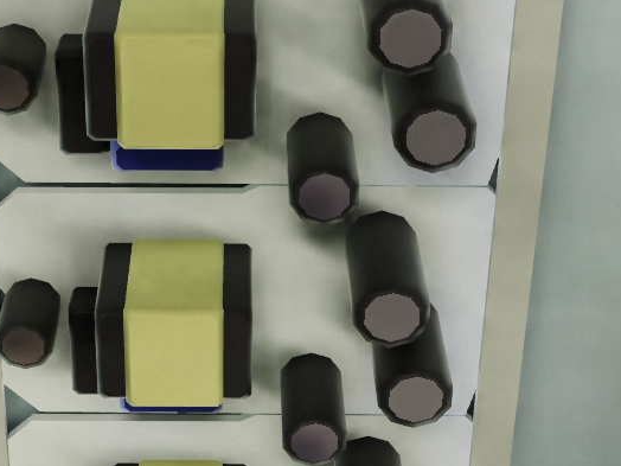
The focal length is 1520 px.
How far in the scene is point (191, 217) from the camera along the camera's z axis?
16.3cm

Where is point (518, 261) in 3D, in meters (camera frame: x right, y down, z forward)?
(0.023, 0.003, 0.167)

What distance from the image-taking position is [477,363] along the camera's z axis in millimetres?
174

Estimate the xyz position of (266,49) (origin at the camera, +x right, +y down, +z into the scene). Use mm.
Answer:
(-4, -19, 154)

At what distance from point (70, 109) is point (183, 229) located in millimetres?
20

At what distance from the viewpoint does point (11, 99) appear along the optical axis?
0.146 meters

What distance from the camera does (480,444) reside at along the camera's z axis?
0.589 ft

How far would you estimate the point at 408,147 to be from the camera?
0.470 ft

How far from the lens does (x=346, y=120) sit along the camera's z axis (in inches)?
6.22

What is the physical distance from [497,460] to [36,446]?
0.177 ft

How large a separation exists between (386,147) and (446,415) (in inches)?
1.41

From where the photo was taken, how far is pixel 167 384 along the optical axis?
156 millimetres

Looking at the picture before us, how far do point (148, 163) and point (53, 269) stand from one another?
21mm

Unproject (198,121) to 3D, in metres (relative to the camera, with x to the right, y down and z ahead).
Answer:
(-0.010, -0.010, 0.142)

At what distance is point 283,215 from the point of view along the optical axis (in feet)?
0.536

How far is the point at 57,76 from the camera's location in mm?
150
